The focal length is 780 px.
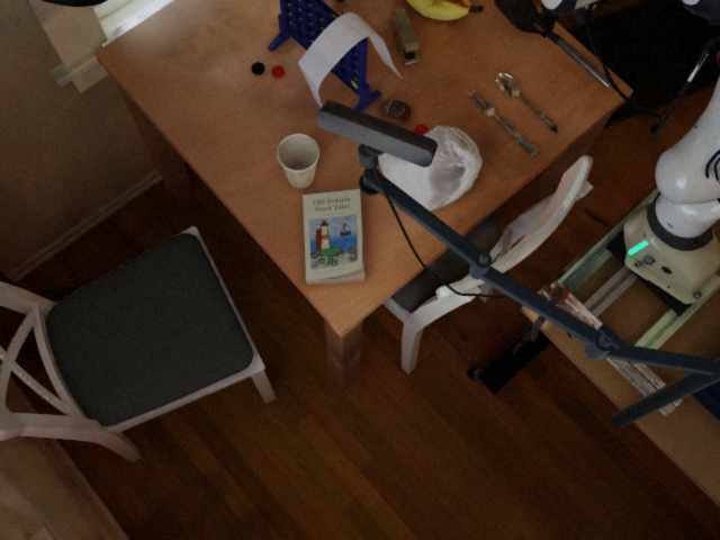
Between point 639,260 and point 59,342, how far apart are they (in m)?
1.33

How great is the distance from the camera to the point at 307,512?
7.249 ft

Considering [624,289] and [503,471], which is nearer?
[624,289]

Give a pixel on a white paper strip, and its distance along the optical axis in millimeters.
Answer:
[316, 61], 1588 millimeters

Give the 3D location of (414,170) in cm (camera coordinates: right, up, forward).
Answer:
(11.6, 21.2, 166.6)

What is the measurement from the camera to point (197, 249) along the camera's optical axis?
1953 millimetres

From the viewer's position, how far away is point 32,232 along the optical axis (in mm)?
2306

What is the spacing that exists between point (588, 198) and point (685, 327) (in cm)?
97.4

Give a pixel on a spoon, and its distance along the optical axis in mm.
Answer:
(502,78), 1827 mm

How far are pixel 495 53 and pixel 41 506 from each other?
1.48 metres

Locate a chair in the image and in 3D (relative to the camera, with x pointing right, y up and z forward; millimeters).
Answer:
(125, 325), at (-561, -133, 1871)

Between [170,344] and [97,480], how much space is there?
0.63 m

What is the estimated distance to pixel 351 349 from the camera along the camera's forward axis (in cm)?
189.4

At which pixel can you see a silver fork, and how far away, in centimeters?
(489, 111), 179.9 centimeters

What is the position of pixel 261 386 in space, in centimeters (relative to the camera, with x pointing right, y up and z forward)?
(-26.0, -30.8, 206.7)

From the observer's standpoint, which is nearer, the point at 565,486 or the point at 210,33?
the point at 210,33

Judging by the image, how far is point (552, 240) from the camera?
250.2 centimetres

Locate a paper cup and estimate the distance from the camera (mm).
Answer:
(297, 156), 1720 mm

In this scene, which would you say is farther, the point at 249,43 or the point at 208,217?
the point at 208,217

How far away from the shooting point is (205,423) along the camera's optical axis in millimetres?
2287

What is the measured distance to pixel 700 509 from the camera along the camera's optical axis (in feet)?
7.33

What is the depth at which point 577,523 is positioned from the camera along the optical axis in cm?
221.4
